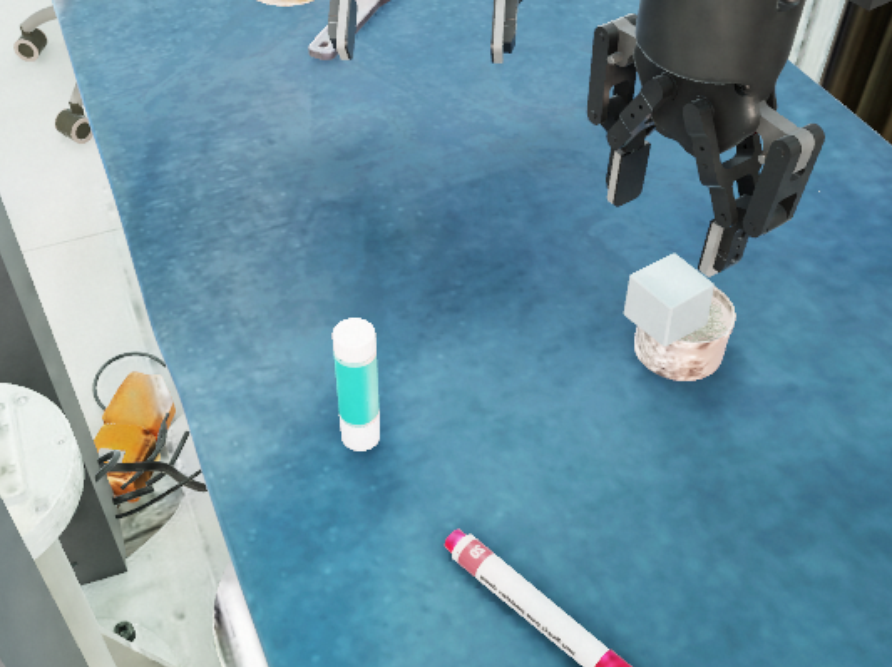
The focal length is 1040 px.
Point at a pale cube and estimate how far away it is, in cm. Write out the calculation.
Position in the image: (663, 303)
Edges: (643, 330), (694, 267)
Apparent span = sqrt((694 - 643)^2 + (330 - 267)^2) = 81 px
True span: about 5.0 cm
Depth = focal length * true span / apparent span = 1040 * 5.0 / 81 = 64.2 cm
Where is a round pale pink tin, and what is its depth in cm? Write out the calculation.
Position in the image: (651, 356)
Edges: (634, 350), (721, 363)
Apparent span = sqrt((721 - 634)^2 + (363 - 350)^2) = 88 px
True span: about 5.6 cm
Depth = focal length * true span / apparent span = 1040 * 5.6 / 88 = 66.2 cm
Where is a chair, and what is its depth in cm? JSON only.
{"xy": [42, 19], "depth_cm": 223.8}
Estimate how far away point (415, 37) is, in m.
0.972
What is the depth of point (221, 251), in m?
0.768
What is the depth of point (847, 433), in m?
0.650
